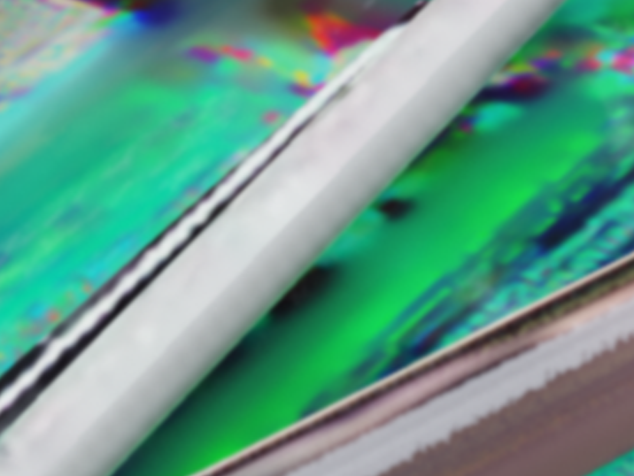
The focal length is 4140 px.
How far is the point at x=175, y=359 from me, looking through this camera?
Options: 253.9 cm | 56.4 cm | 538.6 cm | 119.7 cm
56.4 cm
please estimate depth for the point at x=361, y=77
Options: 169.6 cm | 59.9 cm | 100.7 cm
59.9 cm
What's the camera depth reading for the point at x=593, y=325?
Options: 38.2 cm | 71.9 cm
38.2 cm
